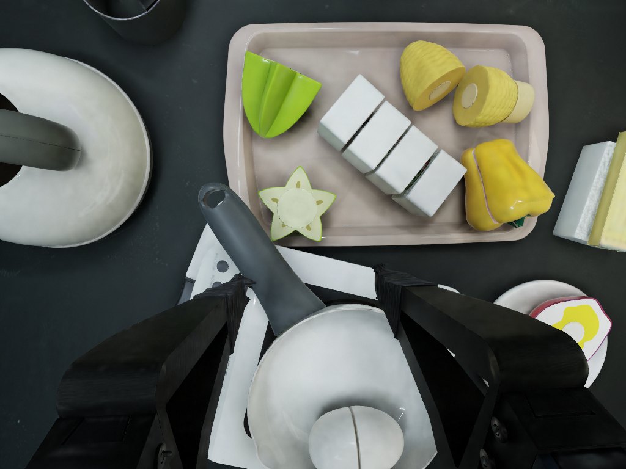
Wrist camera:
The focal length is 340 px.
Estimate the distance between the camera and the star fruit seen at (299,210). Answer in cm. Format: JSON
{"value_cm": 21.9}
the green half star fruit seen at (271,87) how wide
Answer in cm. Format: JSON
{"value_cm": 4.2}
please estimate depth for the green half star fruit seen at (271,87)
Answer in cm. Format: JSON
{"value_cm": 19.9}
